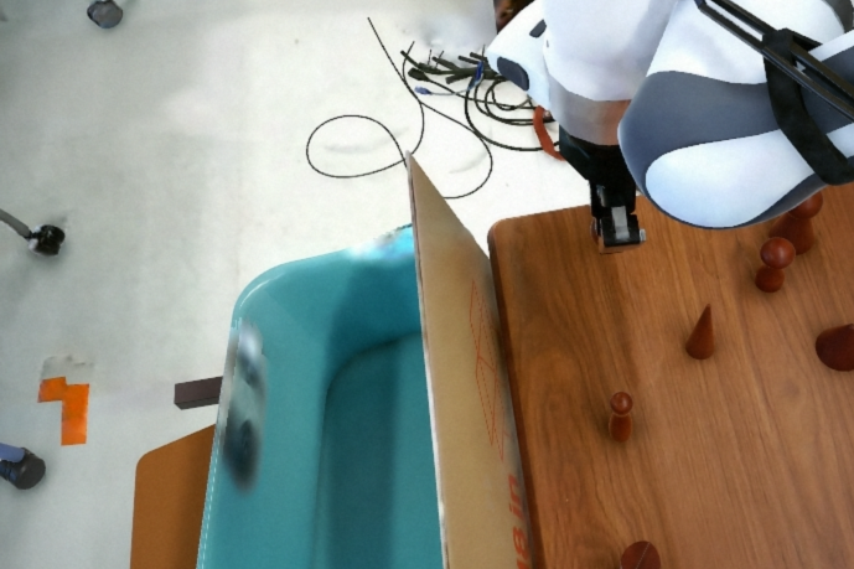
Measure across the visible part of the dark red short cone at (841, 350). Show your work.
Physical size ≈ 3.8 cm
Endpoints: (830, 327), (851, 370)
Size in the image = √((851 − 830)² + (370 − 327)²) = 48 px
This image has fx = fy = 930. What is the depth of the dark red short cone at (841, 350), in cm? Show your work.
Distance from the camera = focal length × physical size / size in the image = 930 × 3.8 / 48 = 73.6 cm
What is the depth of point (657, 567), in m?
0.634
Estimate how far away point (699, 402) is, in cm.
75.6
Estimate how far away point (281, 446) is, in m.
0.858
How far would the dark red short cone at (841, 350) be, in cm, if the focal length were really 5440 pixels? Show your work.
Distance from the camera = focal length × physical size / size in the image = 5440 × 3.8 / 48 = 430.7 cm
